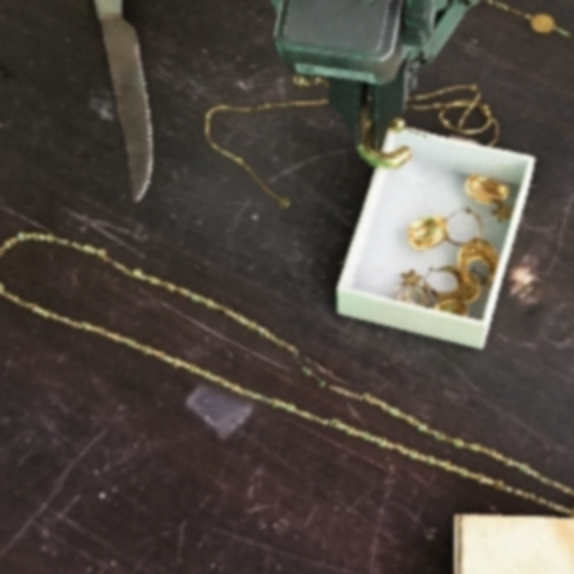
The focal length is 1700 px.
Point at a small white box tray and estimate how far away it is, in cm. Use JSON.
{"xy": [375, 241], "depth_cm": 74.8}
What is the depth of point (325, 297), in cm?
73.9
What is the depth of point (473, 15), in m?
0.803
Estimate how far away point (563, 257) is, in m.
0.741
